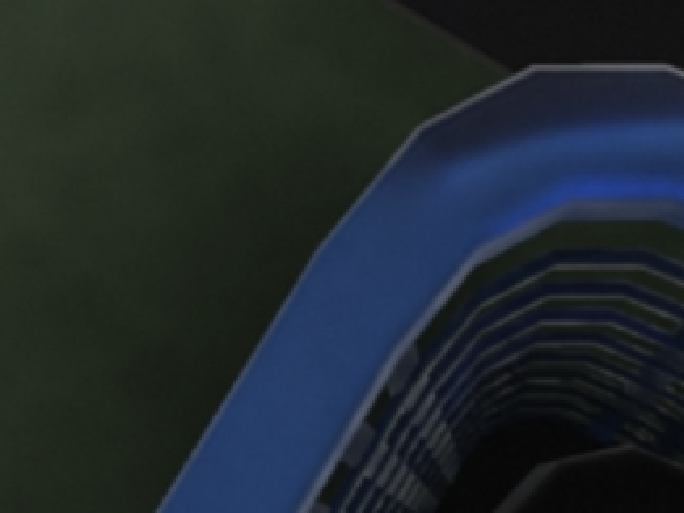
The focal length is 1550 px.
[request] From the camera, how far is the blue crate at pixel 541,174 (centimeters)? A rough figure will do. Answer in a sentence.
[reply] The estimated depth of the blue crate at pixel 541,174 from the camera is 30cm.
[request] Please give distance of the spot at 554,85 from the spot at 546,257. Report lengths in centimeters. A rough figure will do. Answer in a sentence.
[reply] The spot at 554,85 and the spot at 546,257 are 6cm apart.
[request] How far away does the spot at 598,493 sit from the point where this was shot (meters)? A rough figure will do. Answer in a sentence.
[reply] From the viewpoint of this photo, the spot at 598,493 is 0.48m away.
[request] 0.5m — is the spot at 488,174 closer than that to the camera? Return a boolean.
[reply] true
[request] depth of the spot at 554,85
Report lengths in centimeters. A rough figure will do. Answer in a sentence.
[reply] The spot at 554,85 appears at a camera distance of 30cm.
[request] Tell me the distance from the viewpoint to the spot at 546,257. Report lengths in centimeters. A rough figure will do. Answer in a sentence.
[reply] The distance from the camera to the spot at 546,257 is 35cm.
